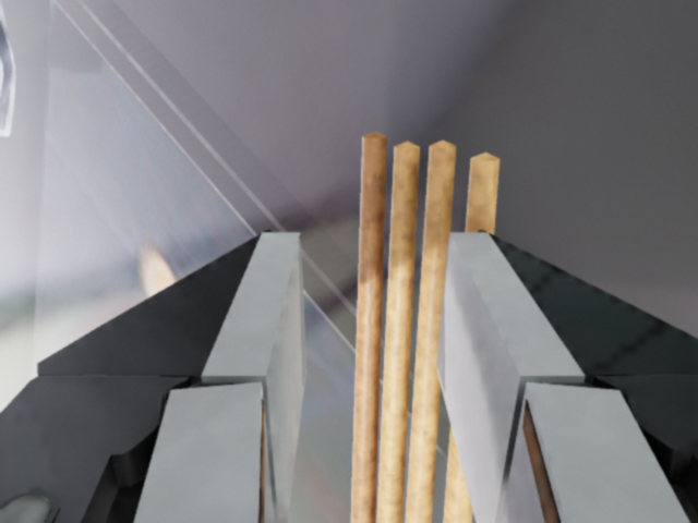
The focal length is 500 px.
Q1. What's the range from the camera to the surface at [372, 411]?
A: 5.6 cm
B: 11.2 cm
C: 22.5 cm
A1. B

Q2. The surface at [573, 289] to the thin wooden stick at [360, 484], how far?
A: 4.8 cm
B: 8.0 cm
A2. B

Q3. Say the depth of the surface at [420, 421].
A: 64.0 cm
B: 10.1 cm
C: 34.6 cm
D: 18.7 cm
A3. B

